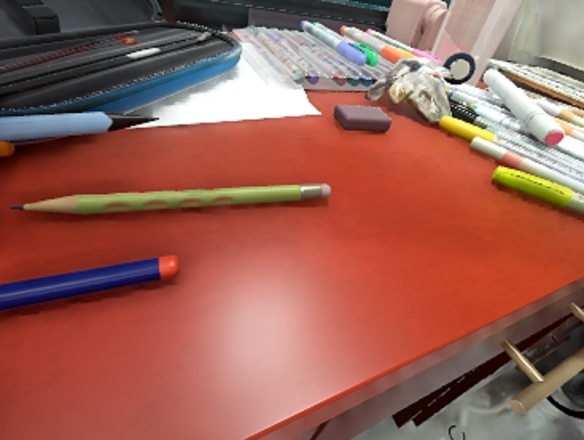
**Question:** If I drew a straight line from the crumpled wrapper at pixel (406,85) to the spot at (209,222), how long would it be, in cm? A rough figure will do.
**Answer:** Roughly 22 cm

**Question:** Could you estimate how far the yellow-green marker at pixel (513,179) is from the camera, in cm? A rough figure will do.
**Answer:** Roughly 19 cm

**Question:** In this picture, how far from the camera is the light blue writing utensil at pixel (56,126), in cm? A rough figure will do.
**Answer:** Roughly 11 cm

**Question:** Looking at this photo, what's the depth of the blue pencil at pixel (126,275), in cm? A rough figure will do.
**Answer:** Roughly 10 cm

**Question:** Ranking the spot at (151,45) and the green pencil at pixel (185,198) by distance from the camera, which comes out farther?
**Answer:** The spot at (151,45)

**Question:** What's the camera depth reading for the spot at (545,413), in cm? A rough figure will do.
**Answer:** Roughly 87 cm

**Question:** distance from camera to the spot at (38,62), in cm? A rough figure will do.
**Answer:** Roughly 18 cm

